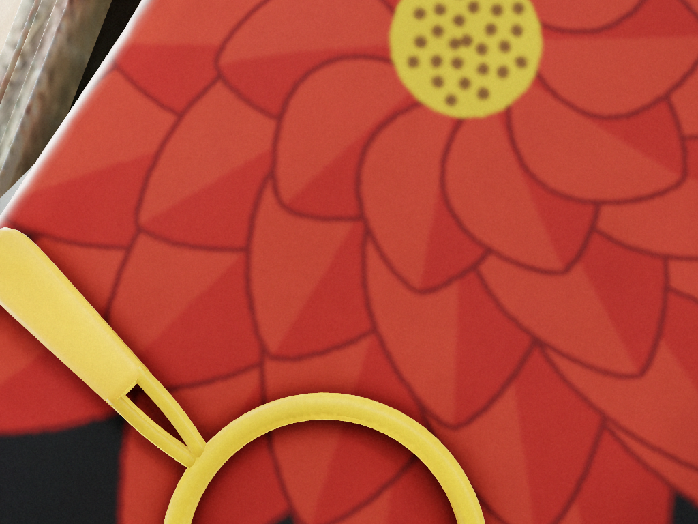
What is the depth value of the point at (514, 348), in metres? Use a full sentence. -> Measured from the camera, the point at (514, 348) is 0.120 m away.
Along the viewing direction, how far away is the point at (201, 24), in metres? Use a full sentence. -> The range from the camera to the point at (201, 24) is 0.125 m.
How far do you reckon the point at (514, 348) is from the point at (46, 138), in metres? Use a full sentence. -> The direct distance between the point at (514, 348) and the point at (46, 138) works out to 0.177 m.
Which one is more in the foreground, the point at (553, 277) or the point at (46, 138)? Use a full sentence. -> The point at (553, 277) and the point at (46, 138) differ in depth, and the closer of them is the point at (553, 277).
Could you estimate how far the point at (16, 476) is from the camera, in metres? Use a full sentence. -> Measured from the camera, the point at (16, 476) is 0.119 m away.
So how far away from us is the point at (204, 512) in this picture, in metres? Use a full sentence. -> From where the picture was taken, the point at (204, 512) is about 0.118 m away.
Let me know the depth of the point at (119, 442). (Unit: metres) Use a full sentence. -> The picture puts the point at (119, 442) at a depth of 0.118 m.
Could you tell me how far apart the point at (201, 24) and the point at (119, 442) really are, in metres? Use a full sentence. -> Measured point to point, the point at (201, 24) and the point at (119, 442) are 0.080 m apart.
